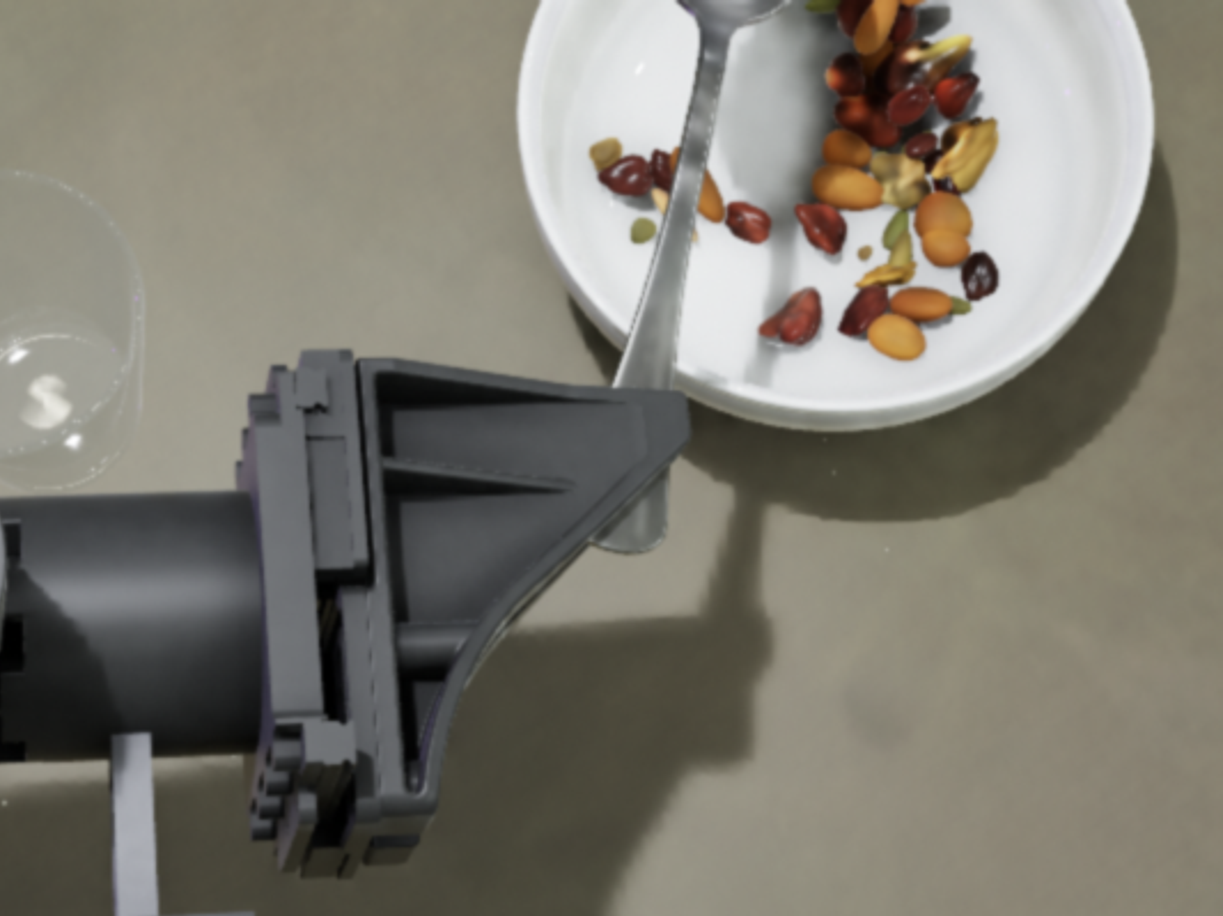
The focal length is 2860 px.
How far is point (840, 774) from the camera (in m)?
0.755
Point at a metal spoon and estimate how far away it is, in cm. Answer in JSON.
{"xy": [652, 345], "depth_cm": 65.2}
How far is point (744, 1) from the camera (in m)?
0.694
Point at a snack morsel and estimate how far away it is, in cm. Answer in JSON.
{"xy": [957, 164], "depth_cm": 77.5}
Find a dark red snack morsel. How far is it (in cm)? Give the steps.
Position in the image: (829, 239)
Opposite edges: (817, 249), (867, 142)
Size in pixels = sqrt((867 - 817)^2 + (249 - 142)^2) = 118 px
Real size: about 3.4 cm
Depth = focal length * real size / size in pixels = 2860 * 3.4 / 118 = 82.4 cm
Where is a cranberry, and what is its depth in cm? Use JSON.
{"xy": [797, 331], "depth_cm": 76.1}
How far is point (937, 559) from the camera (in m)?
0.770
